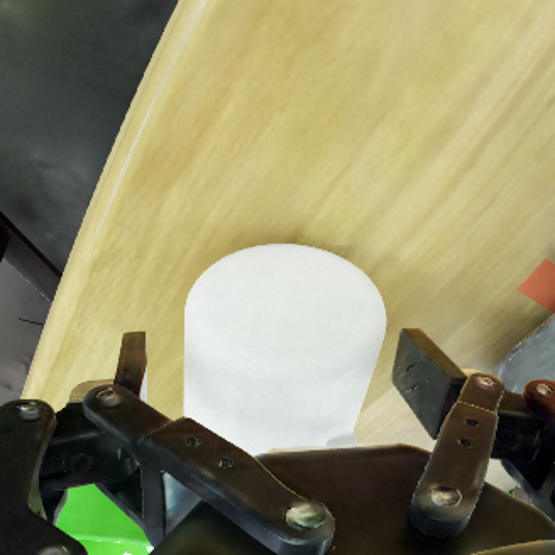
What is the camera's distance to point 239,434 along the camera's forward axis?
15.3 centimetres

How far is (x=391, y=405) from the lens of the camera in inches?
10.93

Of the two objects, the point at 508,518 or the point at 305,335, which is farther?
the point at 305,335

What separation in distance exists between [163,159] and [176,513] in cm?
10.7

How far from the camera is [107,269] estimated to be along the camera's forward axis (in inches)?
7.12

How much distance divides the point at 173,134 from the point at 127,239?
0.149 ft

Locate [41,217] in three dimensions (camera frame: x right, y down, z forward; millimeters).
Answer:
(-519, -140, 1007)

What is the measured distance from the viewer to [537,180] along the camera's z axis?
18.1 cm

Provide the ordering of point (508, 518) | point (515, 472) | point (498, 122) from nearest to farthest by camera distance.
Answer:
point (508, 518)
point (515, 472)
point (498, 122)

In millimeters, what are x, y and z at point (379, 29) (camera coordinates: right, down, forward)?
(33, -74, 135)

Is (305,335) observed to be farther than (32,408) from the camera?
Yes

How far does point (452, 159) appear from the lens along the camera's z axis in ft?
0.56

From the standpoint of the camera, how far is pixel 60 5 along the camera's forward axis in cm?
71.8

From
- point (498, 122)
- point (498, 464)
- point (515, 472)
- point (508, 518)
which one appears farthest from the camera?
point (498, 464)

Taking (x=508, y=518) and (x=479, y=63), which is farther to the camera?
(x=479, y=63)

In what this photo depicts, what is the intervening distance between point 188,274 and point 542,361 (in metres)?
0.18

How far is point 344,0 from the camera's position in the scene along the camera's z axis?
128mm

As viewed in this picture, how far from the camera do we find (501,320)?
0.24m

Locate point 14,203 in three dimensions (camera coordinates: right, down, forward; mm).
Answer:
(-570, -170, 969)

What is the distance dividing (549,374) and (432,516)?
8.15 inches

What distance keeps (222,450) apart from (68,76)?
90.9cm

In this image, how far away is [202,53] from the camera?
132 millimetres

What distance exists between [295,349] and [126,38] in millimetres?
832
